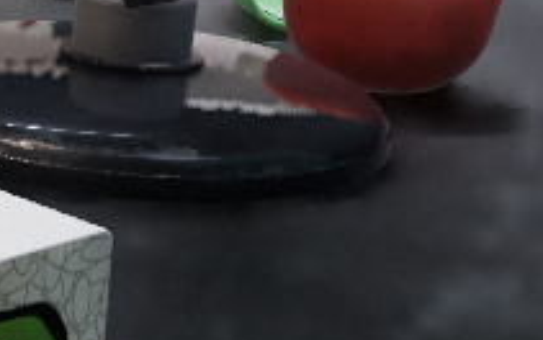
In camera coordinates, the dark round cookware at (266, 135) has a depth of 32 cm.
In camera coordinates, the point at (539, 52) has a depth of 48 cm.
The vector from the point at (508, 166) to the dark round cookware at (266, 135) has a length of 7 cm.
